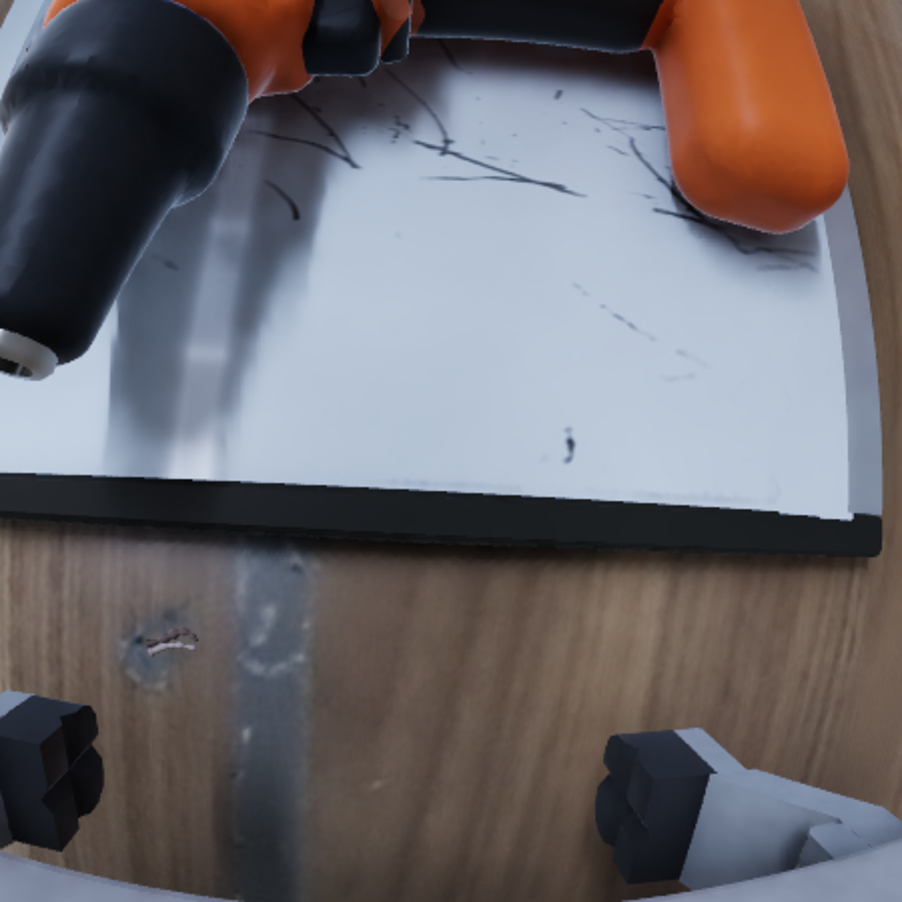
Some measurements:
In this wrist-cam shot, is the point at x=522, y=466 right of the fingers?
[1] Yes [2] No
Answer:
1
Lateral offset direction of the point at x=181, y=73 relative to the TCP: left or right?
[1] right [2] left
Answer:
2
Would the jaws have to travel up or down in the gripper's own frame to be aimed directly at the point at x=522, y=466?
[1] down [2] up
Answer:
2
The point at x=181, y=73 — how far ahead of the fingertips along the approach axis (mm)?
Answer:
7 mm
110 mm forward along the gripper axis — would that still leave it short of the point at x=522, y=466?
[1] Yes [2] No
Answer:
2
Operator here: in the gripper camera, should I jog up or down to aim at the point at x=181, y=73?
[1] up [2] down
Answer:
1
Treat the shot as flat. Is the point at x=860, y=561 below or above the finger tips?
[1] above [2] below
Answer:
1
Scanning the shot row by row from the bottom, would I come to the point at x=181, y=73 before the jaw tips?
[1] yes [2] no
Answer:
2
